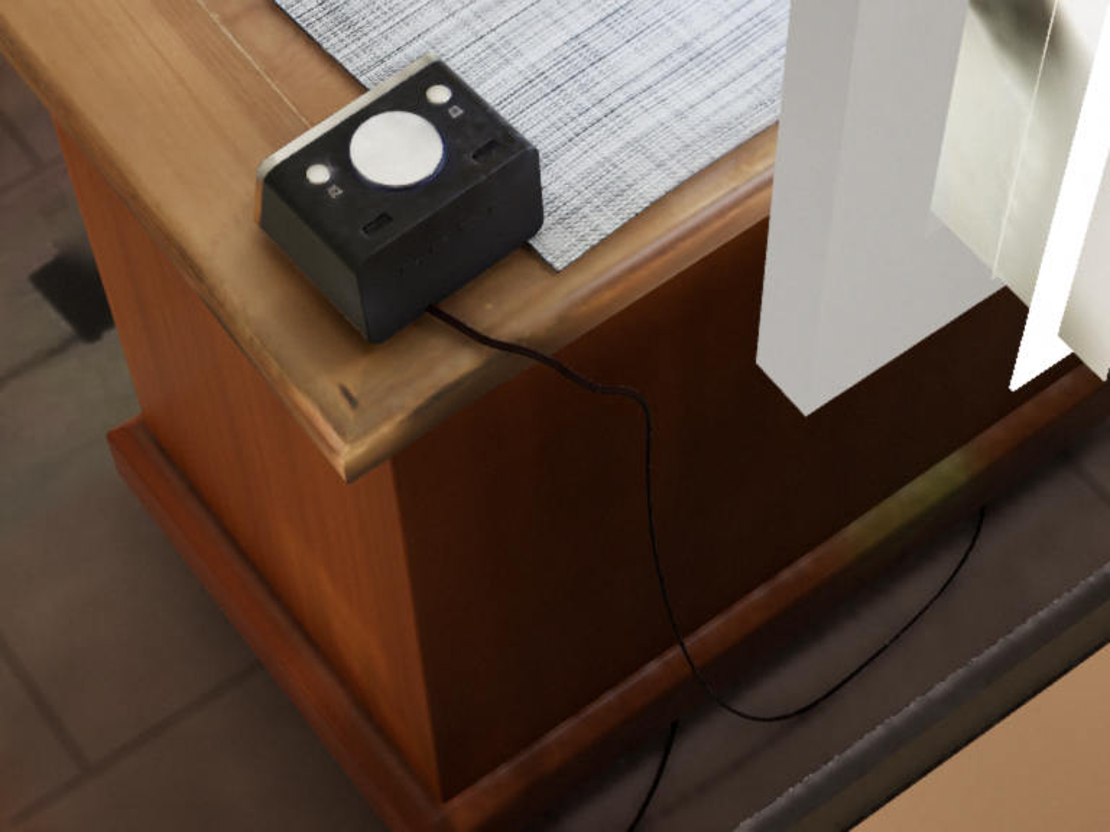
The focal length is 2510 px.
Could you tell me the width of the black alarm clock at x=344, y=213 in cm? 11.1
Depth reading at the alarm clock power cord at x=591, y=384 in cm? 110.8
